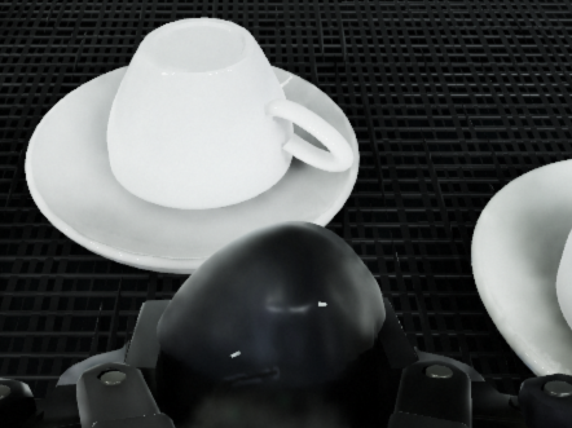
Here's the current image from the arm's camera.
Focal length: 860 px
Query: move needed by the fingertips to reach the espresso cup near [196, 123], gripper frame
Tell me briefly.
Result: Looks like 2.2cm to the left, 3.2cm up and 9.6cm forward.
